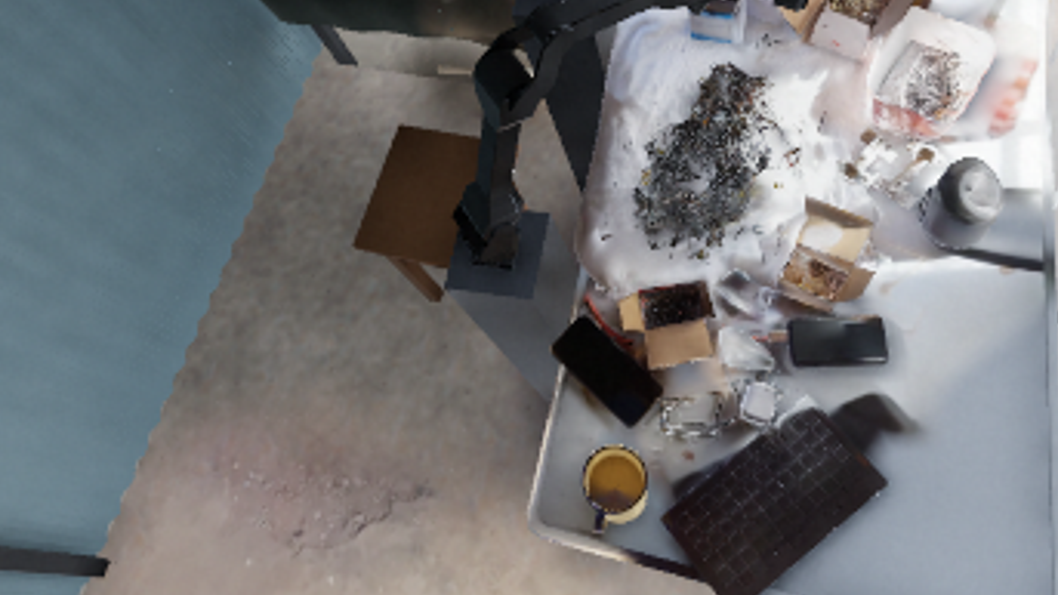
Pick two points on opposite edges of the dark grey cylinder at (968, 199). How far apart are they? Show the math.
Physical size ≈ 11.7 cm
Edges: (931, 237), (995, 173)
Apparent size = sqrt((995 - 931)^2 + (237 - 173)^2) = 91 px
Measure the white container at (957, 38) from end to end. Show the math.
Physical size ≈ 19.0 cm
Edges: (902, 135), (949, 19)
Apparent size = sqrt((949 - 902)^2 + (135 - 19)^2) = 125 px
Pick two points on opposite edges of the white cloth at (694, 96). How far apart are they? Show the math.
Physical size ≈ 37.0 cm
Edges: (605, 92), (847, 104)
Apparent size = sqrt((847 - 605)^2 + (104 - 92)^2) = 242 px
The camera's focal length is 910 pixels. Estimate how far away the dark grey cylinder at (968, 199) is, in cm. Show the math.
Distance from the camera = focal length * physical size / apparent size = 910 * 11.7 / 91 = 117.0 cm
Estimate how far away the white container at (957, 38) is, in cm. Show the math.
Distance from the camera = focal length * physical size / apparent size = 910 * 19.0 / 125 = 138.3 cm
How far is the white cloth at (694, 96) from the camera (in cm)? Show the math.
Distance from the camera = focal length * physical size / apparent size = 910 * 37.0 / 242 = 139.1 cm
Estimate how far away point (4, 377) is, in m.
1.857
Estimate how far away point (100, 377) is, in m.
2.121
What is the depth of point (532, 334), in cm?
152.8
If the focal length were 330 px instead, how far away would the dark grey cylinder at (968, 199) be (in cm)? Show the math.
Distance from the camera = focal length * physical size / apparent size = 330 * 11.7 / 91 = 42.4 cm
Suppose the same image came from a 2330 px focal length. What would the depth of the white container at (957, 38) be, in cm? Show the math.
Distance from the camera = focal length * physical size / apparent size = 2330 * 19.0 / 125 = 354.2 cm
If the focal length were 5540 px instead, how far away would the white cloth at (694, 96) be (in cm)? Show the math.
Distance from the camera = focal length * physical size / apparent size = 5540 * 37.0 / 242 = 847.0 cm
